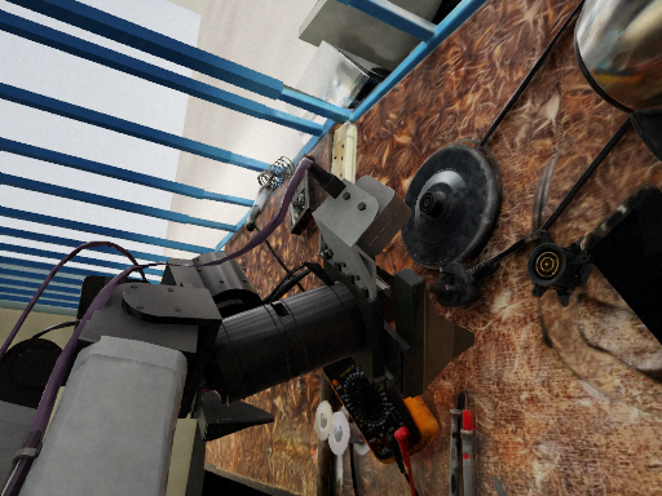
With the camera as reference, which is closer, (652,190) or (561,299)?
(652,190)

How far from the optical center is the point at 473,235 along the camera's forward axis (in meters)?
0.49

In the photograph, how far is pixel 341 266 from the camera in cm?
34.4

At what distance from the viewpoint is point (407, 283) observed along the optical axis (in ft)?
1.02

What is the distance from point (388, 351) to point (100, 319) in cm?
20.2

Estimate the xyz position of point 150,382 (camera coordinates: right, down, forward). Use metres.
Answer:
(-0.088, 0.066, 0.233)

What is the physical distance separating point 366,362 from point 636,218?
0.23 meters

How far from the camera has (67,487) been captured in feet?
0.58

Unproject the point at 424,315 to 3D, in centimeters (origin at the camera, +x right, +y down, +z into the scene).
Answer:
(6.4, 4.6, 32.6)

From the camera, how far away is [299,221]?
827mm

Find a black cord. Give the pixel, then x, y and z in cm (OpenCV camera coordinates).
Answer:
[495,258], at (16.0, 1.1, 46.3)

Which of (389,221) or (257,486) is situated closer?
(389,221)

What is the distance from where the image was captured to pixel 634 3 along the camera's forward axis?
266mm

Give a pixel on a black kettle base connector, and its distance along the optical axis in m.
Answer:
(544, 260), 0.404 m

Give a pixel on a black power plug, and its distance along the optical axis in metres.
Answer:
(458, 283), 0.490 metres

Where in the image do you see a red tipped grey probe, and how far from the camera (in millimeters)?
(467, 450), 449 millimeters

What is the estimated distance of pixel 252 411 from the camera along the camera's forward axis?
22.50 inches

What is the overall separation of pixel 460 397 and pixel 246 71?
0.54 meters

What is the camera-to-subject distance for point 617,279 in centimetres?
36.2

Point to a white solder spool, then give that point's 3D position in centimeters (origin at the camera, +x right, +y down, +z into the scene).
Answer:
(325, 420), at (-0.8, 23.2, 64.2)

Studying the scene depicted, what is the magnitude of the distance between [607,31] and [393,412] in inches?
15.01

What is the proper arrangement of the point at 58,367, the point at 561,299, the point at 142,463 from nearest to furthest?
1. the point at 142,463
2. the point at 58,367
3. the point at 561,299
